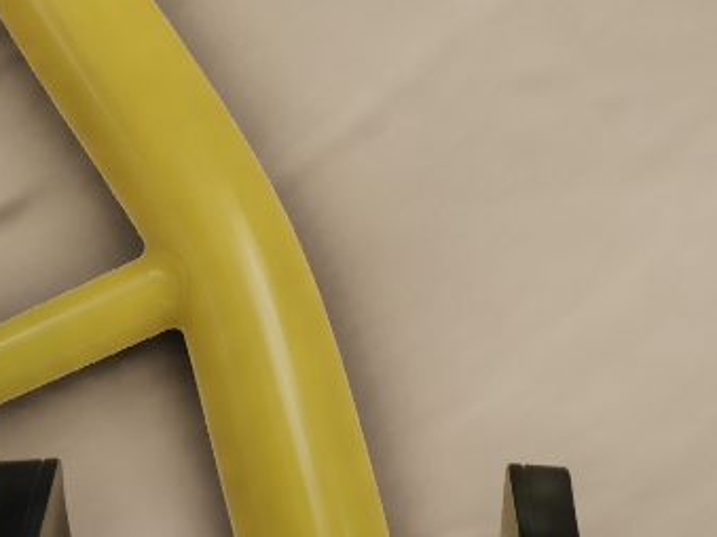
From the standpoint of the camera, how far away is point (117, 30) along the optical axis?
19.2 cm

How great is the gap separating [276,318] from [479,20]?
61 millimetres

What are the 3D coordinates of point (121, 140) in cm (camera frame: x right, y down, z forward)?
(-3.4, -1.8, 19.0)

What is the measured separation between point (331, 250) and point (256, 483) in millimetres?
40

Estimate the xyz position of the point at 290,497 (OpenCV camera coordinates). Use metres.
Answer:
(-0.009, 0.031, 0.182)

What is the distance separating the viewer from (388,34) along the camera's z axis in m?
0.211

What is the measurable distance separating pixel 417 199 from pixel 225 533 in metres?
0.058

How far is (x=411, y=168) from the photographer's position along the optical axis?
0.682 ft

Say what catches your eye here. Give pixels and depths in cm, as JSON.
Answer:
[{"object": "yellow wrench", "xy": [161, 127], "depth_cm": 18.9}]

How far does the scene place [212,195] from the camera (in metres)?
0.188

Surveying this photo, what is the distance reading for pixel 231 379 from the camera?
18.5cm

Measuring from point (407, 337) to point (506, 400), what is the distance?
18 mm

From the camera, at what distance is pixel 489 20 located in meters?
0.211

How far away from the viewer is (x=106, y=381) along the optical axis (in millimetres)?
203

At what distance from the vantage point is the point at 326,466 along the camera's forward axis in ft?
0.603
